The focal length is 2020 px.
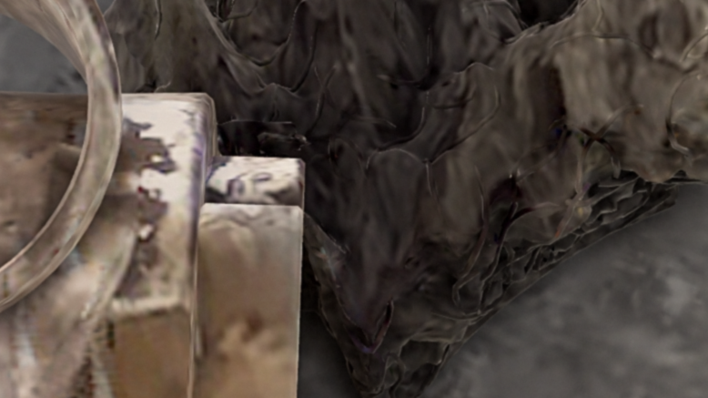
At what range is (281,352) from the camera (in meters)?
0.293

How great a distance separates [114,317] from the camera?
289 mm

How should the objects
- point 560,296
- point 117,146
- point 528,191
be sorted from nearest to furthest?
point 117,146 < point 528,191 < point 560,296

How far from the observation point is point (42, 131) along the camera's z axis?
1.015ft

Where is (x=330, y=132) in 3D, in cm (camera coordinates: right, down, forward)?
(-0.4, -1.2, 36.0)

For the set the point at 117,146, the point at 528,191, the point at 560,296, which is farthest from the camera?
the point at 560,296

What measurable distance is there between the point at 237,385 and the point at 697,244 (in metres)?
0.131

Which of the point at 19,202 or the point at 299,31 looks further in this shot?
the point at 299,31

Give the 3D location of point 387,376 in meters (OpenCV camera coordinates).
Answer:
(0.006, 0.032, 0.369)

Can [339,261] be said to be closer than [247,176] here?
No

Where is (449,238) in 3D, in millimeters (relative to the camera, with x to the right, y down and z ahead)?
(16, 7, 345)

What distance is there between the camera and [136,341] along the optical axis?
0.946 feet

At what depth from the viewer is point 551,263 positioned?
38.6 cm

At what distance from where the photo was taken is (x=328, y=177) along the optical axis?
0.358m

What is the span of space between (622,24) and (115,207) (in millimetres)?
100

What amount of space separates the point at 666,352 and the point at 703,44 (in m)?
0.073

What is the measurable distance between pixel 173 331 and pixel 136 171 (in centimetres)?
2.7

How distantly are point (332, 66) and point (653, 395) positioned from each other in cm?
8.9

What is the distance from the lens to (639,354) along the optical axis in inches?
15.21

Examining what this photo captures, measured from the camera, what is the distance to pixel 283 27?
0.372 metres

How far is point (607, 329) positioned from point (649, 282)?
0.012 meters

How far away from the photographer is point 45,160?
30.3 cm
